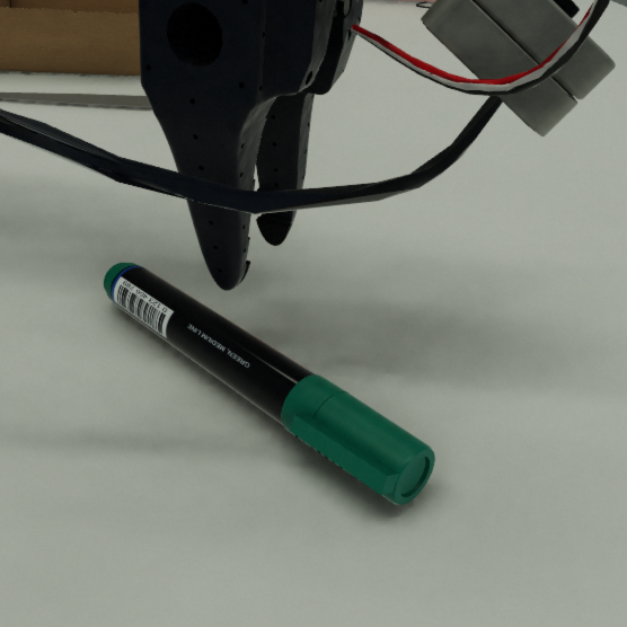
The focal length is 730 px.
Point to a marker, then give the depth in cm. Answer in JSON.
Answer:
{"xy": [255, 373], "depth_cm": 20.7}

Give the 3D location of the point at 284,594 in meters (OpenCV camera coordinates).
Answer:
(-0.006, 0.062, 0.162)

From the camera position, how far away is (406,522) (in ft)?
0.597

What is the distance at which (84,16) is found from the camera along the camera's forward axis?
51.8 centimetres

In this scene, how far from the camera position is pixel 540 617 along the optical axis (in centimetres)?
16.0

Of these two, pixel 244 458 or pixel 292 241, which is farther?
pixel 292 241

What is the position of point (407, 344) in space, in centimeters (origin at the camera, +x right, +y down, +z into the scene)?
(3.2, 1.1, 25.2)

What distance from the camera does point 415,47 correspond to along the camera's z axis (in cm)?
71.0

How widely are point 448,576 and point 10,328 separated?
164mm

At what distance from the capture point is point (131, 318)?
25.7 cm

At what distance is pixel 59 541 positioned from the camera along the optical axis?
0.172 metres

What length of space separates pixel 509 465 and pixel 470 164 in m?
0.255

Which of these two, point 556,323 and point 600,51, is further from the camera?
point 556,323

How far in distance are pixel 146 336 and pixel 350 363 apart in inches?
2.72

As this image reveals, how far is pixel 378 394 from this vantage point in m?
0.227

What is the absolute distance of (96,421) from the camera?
0.687 feet

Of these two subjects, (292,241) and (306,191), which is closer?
(306,191)

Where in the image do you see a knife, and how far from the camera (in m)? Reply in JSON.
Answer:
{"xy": [111, 100], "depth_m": 0.481}

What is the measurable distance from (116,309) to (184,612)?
0.427ft
